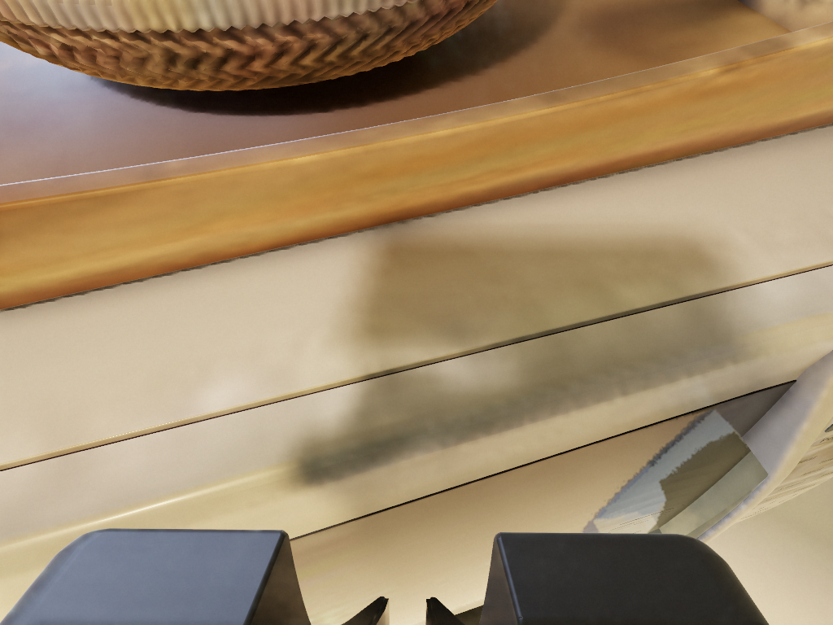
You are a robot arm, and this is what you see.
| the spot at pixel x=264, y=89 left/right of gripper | left |
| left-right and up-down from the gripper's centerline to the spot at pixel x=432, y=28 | right: 0.7 centimetres and up: 15.2 centimetres |
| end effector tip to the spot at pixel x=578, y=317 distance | 9.4 centimetres |
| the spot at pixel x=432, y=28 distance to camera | 16.6 centimetres |
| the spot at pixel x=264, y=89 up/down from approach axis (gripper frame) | up: 13.6 centimetres |
